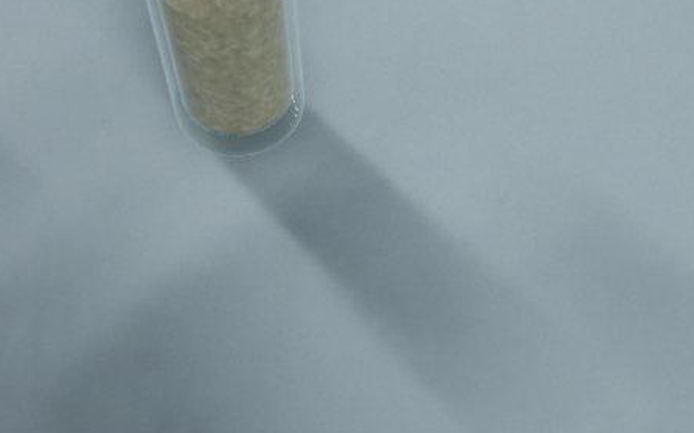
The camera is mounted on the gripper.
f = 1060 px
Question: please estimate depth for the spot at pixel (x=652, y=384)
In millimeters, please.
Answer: 269 millimeters

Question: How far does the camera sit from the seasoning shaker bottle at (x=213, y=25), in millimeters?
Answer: 258 millimeters

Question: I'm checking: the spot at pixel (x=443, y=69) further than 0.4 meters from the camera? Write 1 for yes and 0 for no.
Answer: 0

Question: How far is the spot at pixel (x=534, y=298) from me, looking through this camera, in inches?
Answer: 11.1 inches

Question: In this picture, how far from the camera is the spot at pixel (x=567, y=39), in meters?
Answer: 0.330 meters

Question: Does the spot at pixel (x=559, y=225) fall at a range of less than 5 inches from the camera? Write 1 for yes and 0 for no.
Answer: 0

